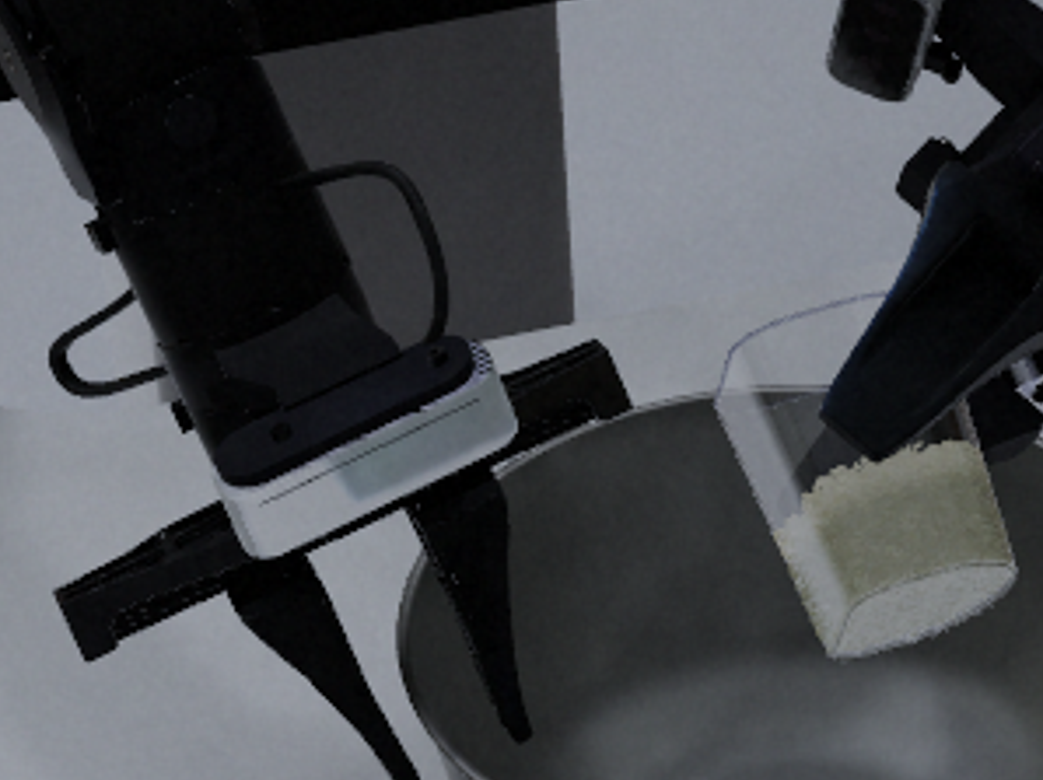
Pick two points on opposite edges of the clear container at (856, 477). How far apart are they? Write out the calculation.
Physical size: about 6.2 cm
Opposite edges: (766, 519), (972, 425)
Apparent size = sqrt((972 - 766)^2 + (519 - 425)^2) = 226 px
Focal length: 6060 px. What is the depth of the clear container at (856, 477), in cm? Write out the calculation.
Depth = focal length * physical size / apparent size = 6060 * 6.2 / 226 = 166.2 cm
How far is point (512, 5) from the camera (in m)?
2.139
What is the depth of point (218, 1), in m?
1.591
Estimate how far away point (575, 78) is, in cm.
282.8
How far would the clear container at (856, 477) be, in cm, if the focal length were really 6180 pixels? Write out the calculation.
Depth = focal length * physical size / apparent size = 6180 * 6.2 / 226 = 169.5 cm
